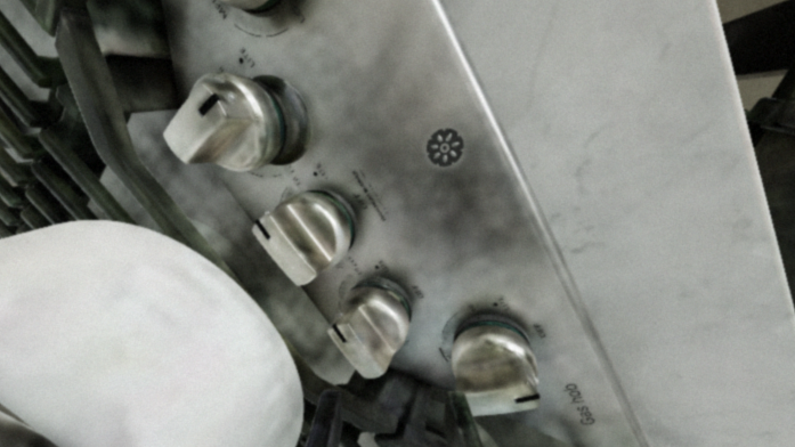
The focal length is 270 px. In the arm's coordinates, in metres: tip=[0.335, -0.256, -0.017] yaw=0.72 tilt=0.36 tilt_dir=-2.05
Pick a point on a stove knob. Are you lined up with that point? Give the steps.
Stove knob: at (364, 313)
Going straight down, the gripper lands at: (422, 312)
Error right in the image ≈ -0.026 m
Error up in the image ≈ 0.015 m
Image right, in the arm's axes = (cos(yaw), sin(yaw)) = (cos(0.72), sin(0.72)) = (0.752, 0.659)
Image up, in the arm's axes = (-sin(yaw), cos(yaw)) = (-0.659, 0.752)
Move = error right · image right + error up · image up = -0.026 · (0.752, 0.659) + 0.015 · (-0.659, 0.752) = (-0.029, -0.006) m
Target = tip + move = (0.335, -0.256) + (-0.029, -0.006) = (0.306, -0.262) m
Length of the move = √((-0.029)² + (-0.006)²) = 0.030 m
Lined up (within 0.02 m)? 0.030 ≥ 0.02, so no
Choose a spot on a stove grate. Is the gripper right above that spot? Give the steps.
Stove grate: at (124, 19)
Going straight down, the gripper lands at: (422, 312)
Error right in the image ≈ -0.152 m
Error up in the image ≈ 0.148 m
Image right, in the arm's axes = (cos(yaw), sin(yaw)) = (cos(0.72), sin(0.72)) = (0.752, 0.659)
Image up, in the arm's axes = (-sin(yaw), cos(yaw)) = (-0.659, 0.752)
Move = error right · image right + error up · image up = -0.152 · (0.752, 0.659) + 0.148 · (-0.659, 0.752) = (-0.212, 0.011) m
Target = tip + move = (0.335, -0.256) + (-0.212, 0.011) = (0.123, -0.245) m
Length of the move = √((-0.212)² + 0.011²) = 0.212 m
Lined up (within 0.02 m)? 0.212 ≥ 0.02, so no
